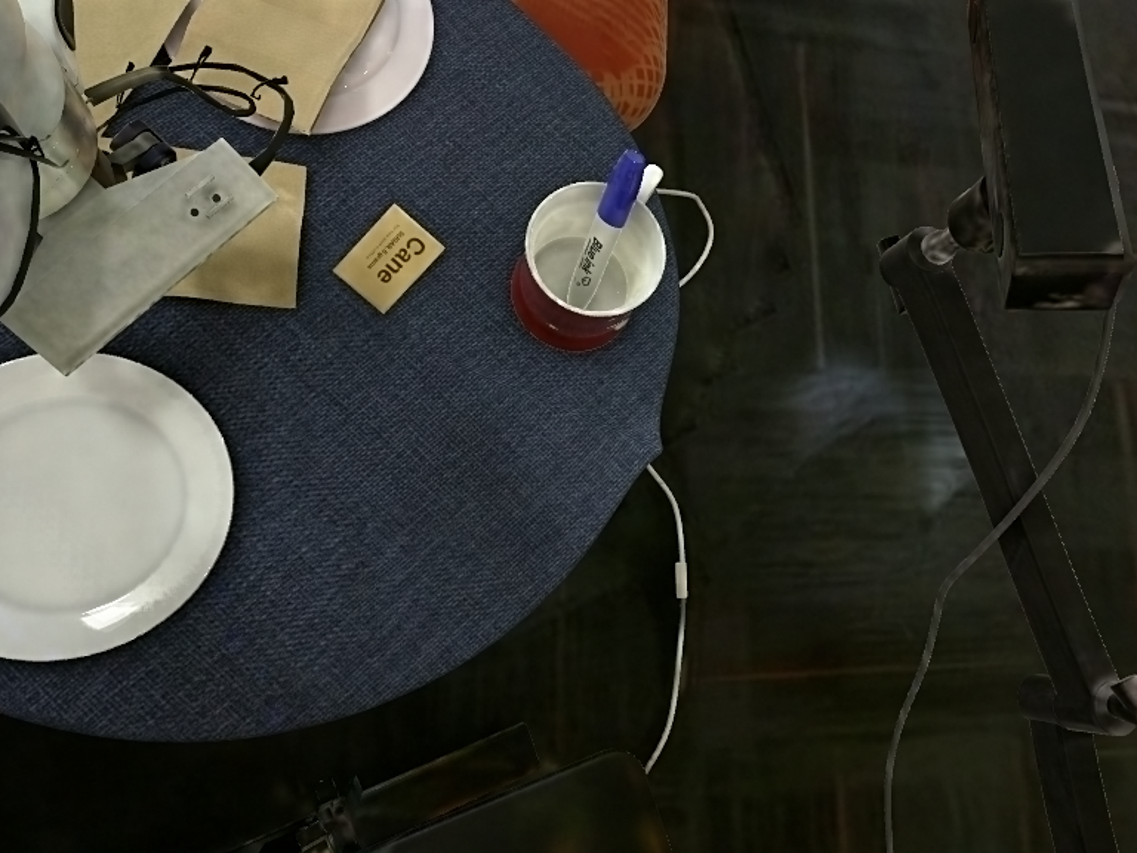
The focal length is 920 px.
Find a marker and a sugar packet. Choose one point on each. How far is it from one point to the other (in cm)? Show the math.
Marker: at (587, 267), depth ≈ 63.9 cm
Sugar packet: at (378, 261), depth ≈ 65.0 cm
Gap across the image ≈ 14.9 cm
Depth gap = 65.0 − 63.9 = 1.1 cm
Total distance = √(gap across the image² + depth gap²) = √(14.9² + 1.1²) = 14.9 cm
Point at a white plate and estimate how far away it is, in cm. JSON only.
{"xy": [101, 492], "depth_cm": 58.0}
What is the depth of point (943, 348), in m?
0.437
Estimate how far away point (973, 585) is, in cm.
152.1
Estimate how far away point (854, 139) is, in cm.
162.4
